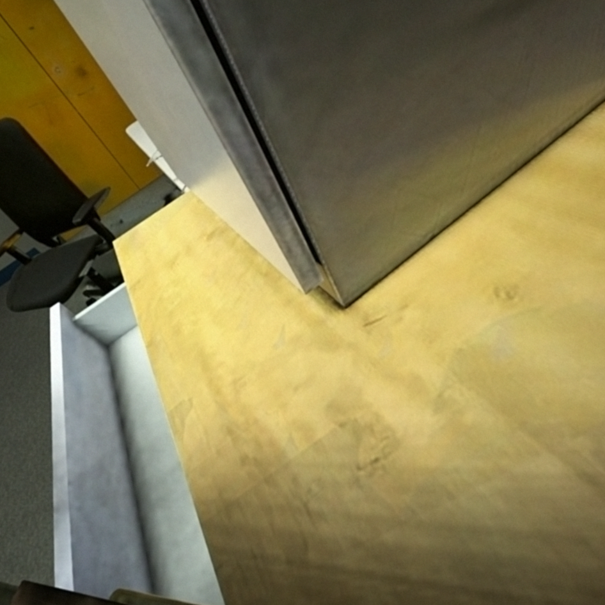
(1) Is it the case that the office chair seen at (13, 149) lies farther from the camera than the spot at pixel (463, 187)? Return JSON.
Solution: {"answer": true}
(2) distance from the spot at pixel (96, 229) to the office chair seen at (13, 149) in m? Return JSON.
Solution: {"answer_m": 0.428}
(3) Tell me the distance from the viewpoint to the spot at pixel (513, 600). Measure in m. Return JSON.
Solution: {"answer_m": 0.186}
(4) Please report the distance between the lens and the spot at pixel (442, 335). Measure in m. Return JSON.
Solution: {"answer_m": 0.296}
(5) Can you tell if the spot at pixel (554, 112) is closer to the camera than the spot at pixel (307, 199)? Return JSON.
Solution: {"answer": false}
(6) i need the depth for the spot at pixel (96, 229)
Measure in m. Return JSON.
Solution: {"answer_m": 1.686}
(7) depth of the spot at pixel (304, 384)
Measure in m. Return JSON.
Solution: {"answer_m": 0.314}
